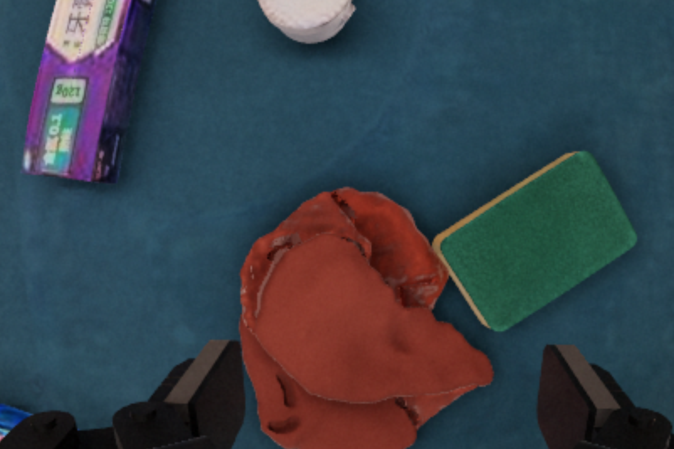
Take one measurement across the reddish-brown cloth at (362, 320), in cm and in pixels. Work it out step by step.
True span ≈ 13.6 cm
Edge pixels: (248, 373), (445, 283)
Span in the image = sqrt((445 - 248)^2 + (373 - 283)^2) = 217 px
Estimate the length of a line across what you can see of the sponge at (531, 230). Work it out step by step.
True span ≈ 7.0 cm
Edge pixels: (506, 191), (569, 289)
Span in the image = sqrt((569 - 506)^2 + (289 - 191)^2) = 117 px
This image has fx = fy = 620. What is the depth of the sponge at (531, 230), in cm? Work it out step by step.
Depth = focal length * true span / span in the image = 620 * 7.0 / 117 = 37.1 cm
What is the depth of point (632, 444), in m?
0.10
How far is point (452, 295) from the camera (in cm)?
39.5
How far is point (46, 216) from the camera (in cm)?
38.3
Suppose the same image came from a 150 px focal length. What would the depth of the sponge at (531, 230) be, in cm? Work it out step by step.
Depth = focal length * true span / span in the image = 150 * 7.0 / 117 = 9.0 cm
